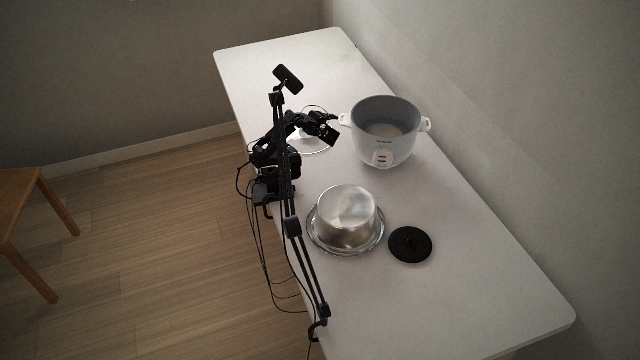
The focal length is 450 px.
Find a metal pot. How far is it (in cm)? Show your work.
Pixel: (342, 225)
Opposite edges: (317, 202), (378, 243)
Apparent size = √((378 − 317)² + (243 − 202)²) = 73 px
True size ≈ 21.0 cm
Depth = focal length × true size / apparent size = 450 × 21.0 / 73 = 129.5 cm
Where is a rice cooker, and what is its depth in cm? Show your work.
Pixel: (384, 116)
Opposite edges: (354, 149), (415, 106)
Apparent size = √((415 − 354)² + (149 − 106)²) = 75 px
True size ≈ 23.6 cm
Depth = focal length × true size / apparent size = 450 × 23.6 / 75 = 141.6 cm
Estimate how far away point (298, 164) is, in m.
1.345
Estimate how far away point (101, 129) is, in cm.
243.3
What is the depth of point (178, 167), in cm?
255.1
